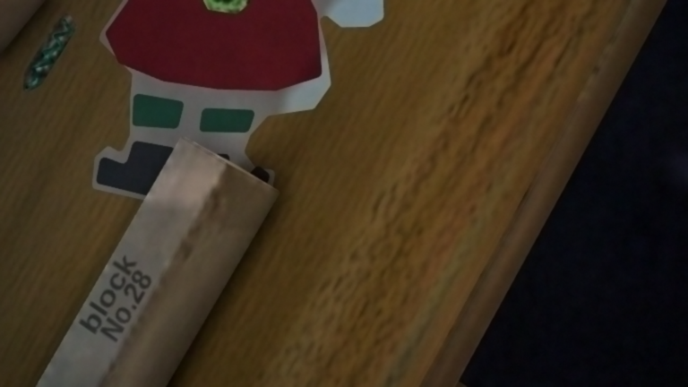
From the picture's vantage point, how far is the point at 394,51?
1.529 feet

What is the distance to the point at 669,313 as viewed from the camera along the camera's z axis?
0.985m

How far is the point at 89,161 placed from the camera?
1.628 ft

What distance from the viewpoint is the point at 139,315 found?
448 millimetres

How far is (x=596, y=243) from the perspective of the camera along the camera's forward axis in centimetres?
101.1

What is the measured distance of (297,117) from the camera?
47.3 cm

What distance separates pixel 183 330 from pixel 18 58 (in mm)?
92

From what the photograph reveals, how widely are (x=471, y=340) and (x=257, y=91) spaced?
0.078m

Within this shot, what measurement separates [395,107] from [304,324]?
2.05 inches

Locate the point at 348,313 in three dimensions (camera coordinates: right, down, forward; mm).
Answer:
(1, 26, 455)

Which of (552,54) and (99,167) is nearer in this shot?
(552,54)

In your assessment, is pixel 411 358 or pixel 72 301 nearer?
pixel 411 358

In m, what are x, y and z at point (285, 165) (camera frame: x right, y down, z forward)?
(-0.013, -0.006, 0.471)

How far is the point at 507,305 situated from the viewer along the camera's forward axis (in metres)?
1.024

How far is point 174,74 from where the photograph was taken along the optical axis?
0.491 m

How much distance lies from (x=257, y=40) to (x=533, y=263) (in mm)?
556

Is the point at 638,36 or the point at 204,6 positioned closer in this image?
the point at 638,36
